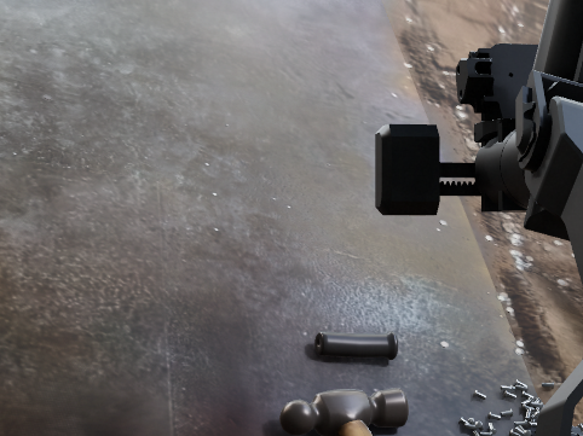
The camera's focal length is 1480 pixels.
* **the wooden handled hammer at pixel column 336, row 410 depth value:** 1204 millimetres
* **spatial distance the point at column 457, row 170 to the point at column 492, row 432:** 357 millimetres
* **the point at column 479, row 135 camera distance:** 986 millimetres
